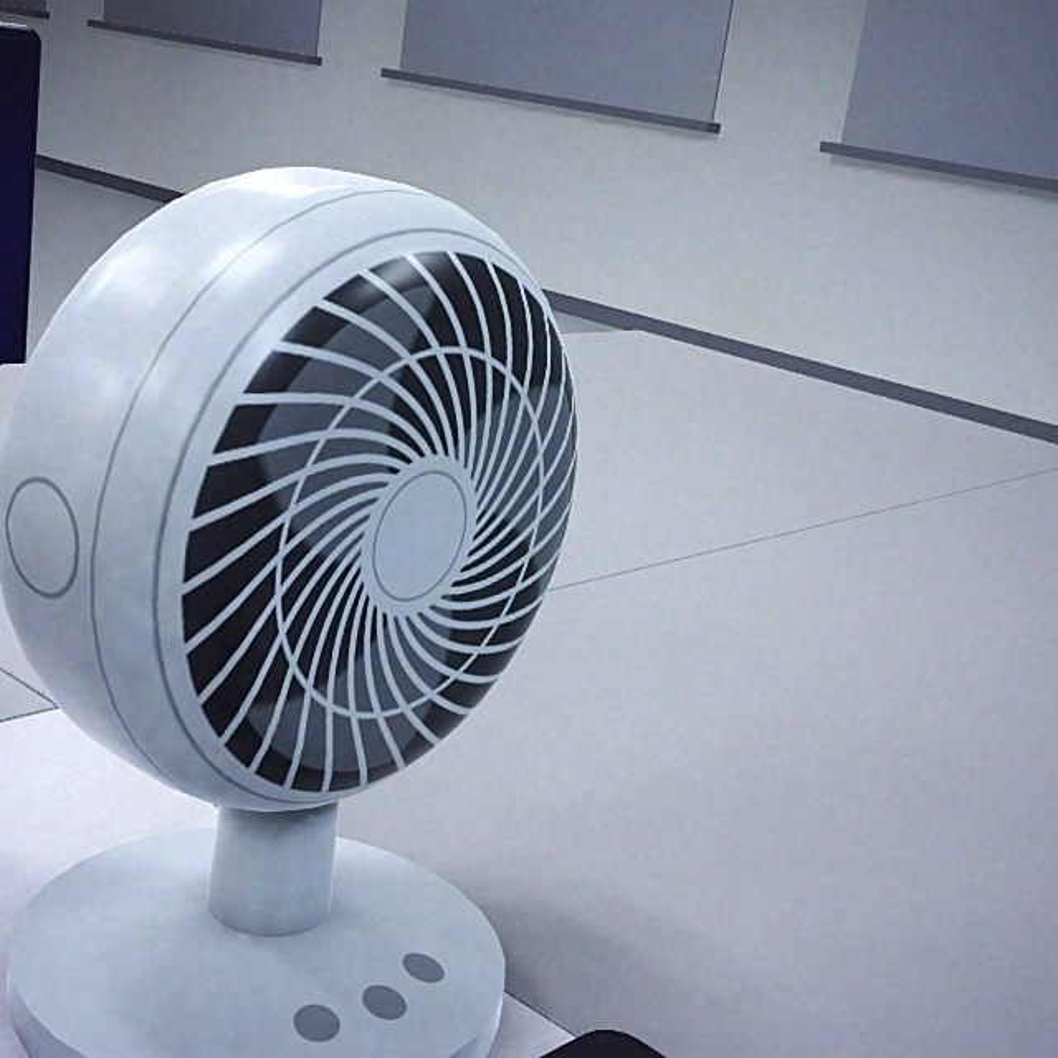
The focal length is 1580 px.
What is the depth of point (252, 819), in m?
0.487
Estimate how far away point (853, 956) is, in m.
0.595
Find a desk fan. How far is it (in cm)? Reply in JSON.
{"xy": [311, 374], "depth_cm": 40.0}
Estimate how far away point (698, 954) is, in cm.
58.1
